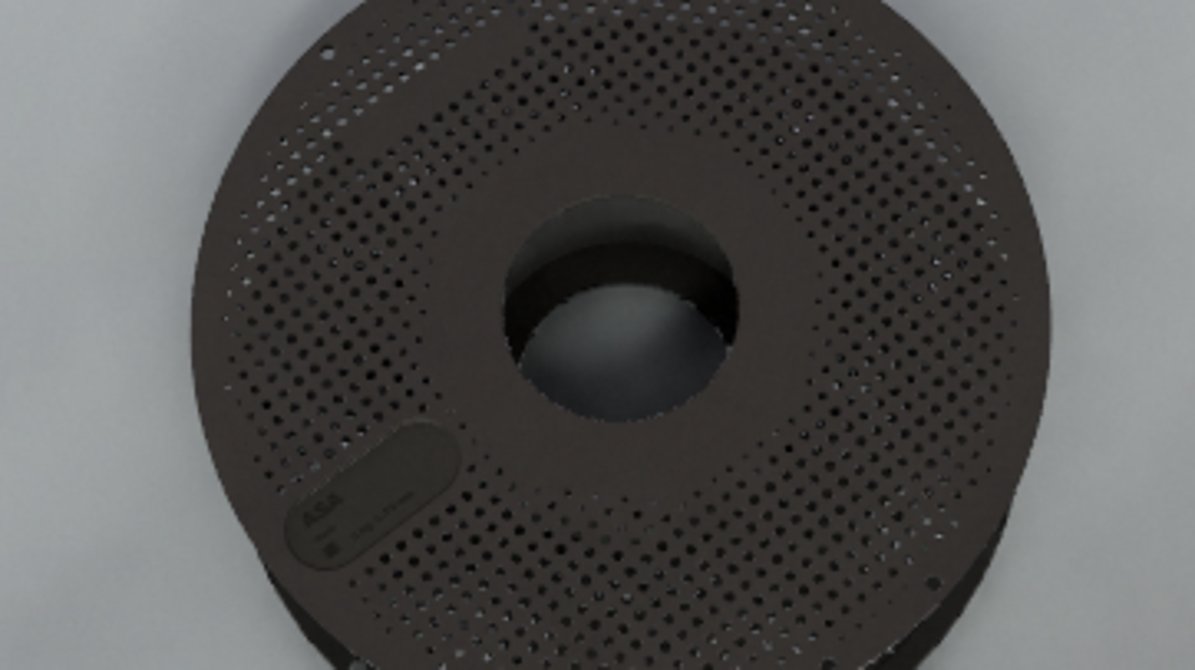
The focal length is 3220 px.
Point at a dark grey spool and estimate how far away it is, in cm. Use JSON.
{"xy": [470, 255], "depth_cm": 75.7}
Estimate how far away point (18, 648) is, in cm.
79.1
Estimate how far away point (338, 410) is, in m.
0.74
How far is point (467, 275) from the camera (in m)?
0.76
